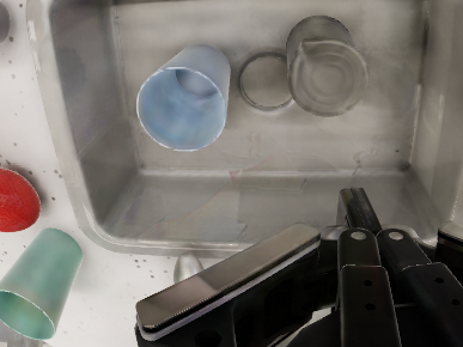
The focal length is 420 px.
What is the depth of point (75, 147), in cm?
22.7
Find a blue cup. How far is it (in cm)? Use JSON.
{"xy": [182, 87], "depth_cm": 28.0}
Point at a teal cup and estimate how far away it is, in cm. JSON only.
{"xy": [18, 302], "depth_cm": 23.4}
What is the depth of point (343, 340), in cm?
7.7
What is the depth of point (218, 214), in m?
0.275
